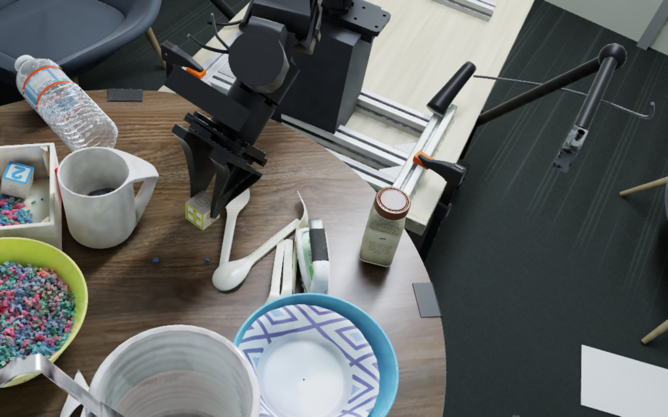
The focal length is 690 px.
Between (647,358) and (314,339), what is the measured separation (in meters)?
1.695

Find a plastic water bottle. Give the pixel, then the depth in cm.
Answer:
(62, 116), 89.0 cm

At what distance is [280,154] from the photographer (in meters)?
0.985

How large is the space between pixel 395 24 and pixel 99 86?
4.203ft

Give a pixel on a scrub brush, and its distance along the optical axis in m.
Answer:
(306,242), 0.857 m

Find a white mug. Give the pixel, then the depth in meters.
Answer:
(114,222), 0.800 meters

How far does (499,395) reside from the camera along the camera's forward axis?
1944 millimetres

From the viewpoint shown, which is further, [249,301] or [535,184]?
[535,184]

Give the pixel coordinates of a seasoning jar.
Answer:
(374, 240)

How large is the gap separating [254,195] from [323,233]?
0.152 metres

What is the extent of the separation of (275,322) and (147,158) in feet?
1.106

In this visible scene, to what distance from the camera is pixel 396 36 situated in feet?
5.382

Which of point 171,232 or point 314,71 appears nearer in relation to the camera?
point 171,232

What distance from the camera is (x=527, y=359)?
80.10 inches

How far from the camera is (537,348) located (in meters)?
2.067

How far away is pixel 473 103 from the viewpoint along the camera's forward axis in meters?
1.521

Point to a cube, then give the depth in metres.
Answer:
(196,207), 0.821 metres

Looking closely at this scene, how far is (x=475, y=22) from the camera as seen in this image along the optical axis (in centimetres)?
172.7

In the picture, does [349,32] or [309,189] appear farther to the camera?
[349,32]

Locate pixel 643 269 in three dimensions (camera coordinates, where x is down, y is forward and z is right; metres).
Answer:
(0.208, 2.341, 1.055)

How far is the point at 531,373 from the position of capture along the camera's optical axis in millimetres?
2008

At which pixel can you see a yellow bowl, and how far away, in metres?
[43, 253], 0.754 metres

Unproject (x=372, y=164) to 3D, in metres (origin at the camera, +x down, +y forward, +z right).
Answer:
(-0.086, 1.344, 0.076)
